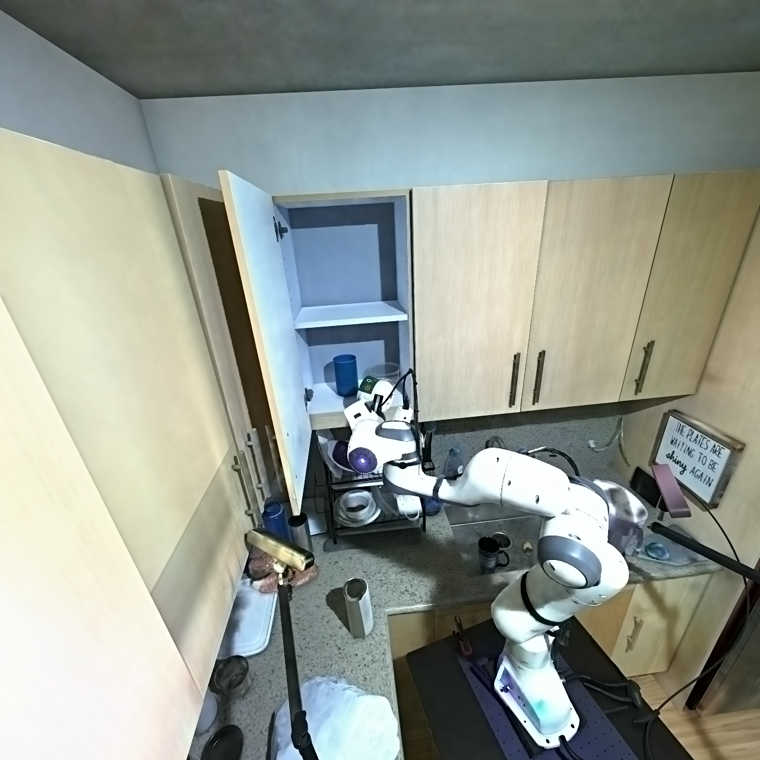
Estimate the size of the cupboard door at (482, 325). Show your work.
Real size ≈ 77.1 cm
Opposite edges: (479, 184), (484, 415)
Size in the image = √((484 - 479)² + (415 - 184)²) = 231 px
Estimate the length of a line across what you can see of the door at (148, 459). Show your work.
Real size ≈ 76.7 cm
Opposite edges: (51, 143), (213, 668)
Size in the image = √((213 - 51)² + (668 - 143)²) = 549 px
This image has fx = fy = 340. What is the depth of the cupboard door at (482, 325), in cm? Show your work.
Distance = focal length × real size / size in the image = 340 × 77.1 / 231 = 113.5 cm
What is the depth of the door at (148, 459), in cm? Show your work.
Distance = focal length × real size / size in the image = 340 × 76.7 / 549 = 47.5 cm
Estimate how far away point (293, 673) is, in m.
0.608
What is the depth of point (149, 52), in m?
0.842
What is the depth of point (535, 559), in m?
1.558
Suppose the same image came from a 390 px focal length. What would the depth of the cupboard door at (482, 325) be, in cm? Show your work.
Distance = focal length × real size / size in the image = 390 × 77.1 / 231 = 130.2 cm
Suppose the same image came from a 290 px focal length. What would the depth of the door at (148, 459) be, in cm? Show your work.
Distance = focal length × real size / size in the image = 290 × 76.7 / 549 = 40.5 cm
